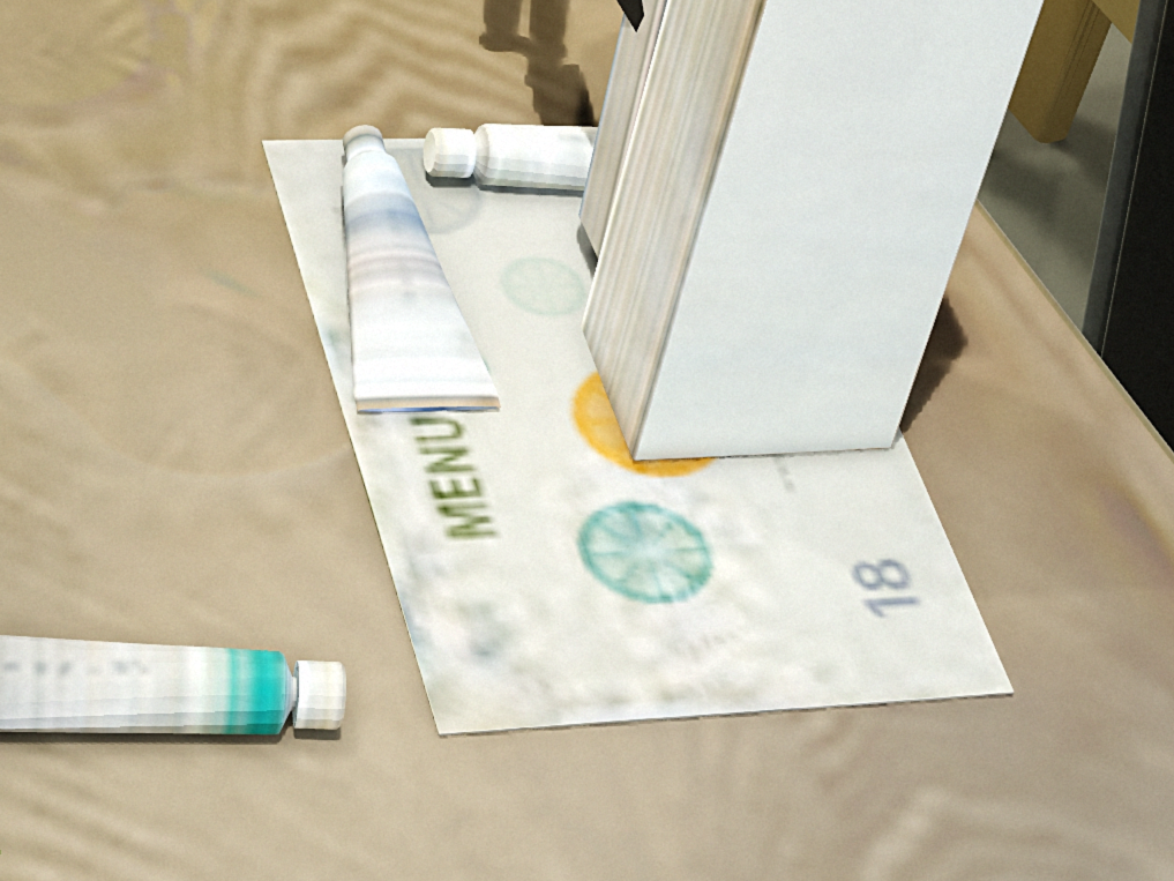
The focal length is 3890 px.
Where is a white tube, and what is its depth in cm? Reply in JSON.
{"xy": [224, 681], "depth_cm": 91.8}
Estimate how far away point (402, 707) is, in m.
0.95
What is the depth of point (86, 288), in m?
1.03
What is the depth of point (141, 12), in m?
1.12
